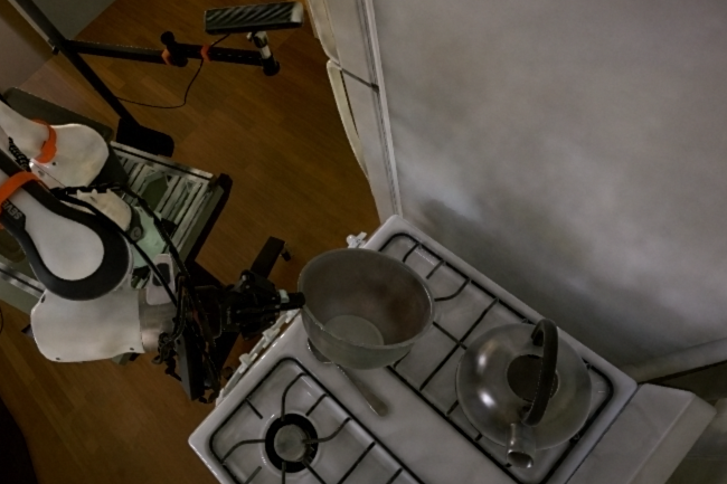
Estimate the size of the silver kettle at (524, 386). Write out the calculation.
Physical size ≈ 18.7 cm
Endpoints: (472, 425), (574, 349)
Apparent size = √((574 − 472)² + (425 − 349)²) = 127 px
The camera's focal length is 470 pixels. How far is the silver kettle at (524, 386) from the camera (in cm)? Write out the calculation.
Depth = focal length × physical size / apparent size = 470 × 18.7 / 127 = 69.2 cm
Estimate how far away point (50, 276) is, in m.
0.51
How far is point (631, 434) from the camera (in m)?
0.69
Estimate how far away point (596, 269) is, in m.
0.76
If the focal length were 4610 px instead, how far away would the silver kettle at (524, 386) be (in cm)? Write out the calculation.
Depth = focal length × physical size / apparent size = 4610 × 18.7 / 127 = 678.8 cm
